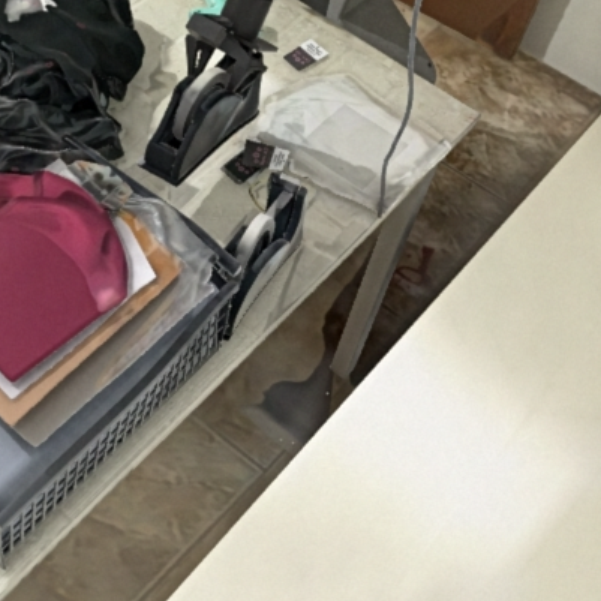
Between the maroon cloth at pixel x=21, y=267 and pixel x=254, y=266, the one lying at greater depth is pixel x=254, y=266.
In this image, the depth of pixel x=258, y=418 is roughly 209 cm.
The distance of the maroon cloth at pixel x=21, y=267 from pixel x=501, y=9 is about 205 cm.
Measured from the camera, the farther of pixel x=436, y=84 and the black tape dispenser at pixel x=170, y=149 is pixel x=436, y=84.
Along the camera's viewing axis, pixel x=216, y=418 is 207 cm out.
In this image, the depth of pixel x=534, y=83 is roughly 280 cm.
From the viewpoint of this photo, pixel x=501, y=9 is 274 cm away.
